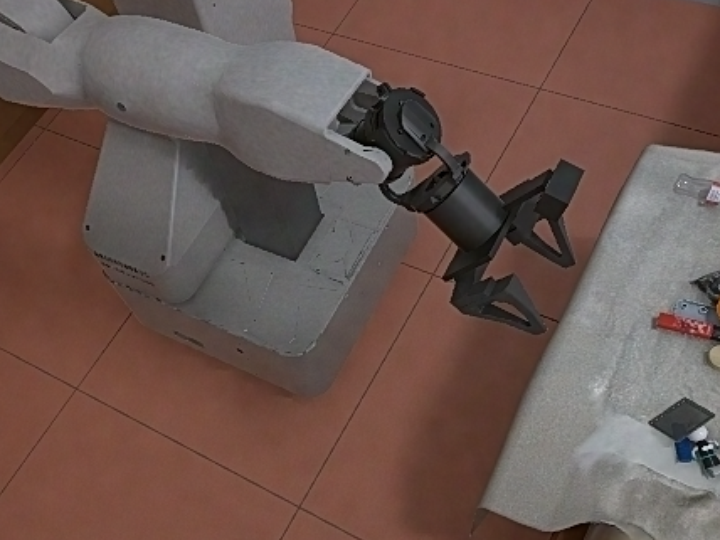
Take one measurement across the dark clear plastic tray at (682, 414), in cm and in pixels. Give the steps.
True size ~ 6.3 cm
Edge pixels: (661, 433), (701, 405)
Size in pixels = sqrt((701 - 661)**2 + (433 - 405)**2) = 49 px
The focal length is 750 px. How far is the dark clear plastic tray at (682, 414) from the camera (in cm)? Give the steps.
Depth = focal length * true size / size in pixels = 750 * 6.3 / 49 = 96.4 cm
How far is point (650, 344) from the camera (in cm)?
99.7
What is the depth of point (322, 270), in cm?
143.4
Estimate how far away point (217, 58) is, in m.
0.682
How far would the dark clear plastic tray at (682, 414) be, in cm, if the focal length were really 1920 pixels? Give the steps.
Depth = focal length * true size / size in pixels = 1920 * 6.3 / 49 = 246.9 cm
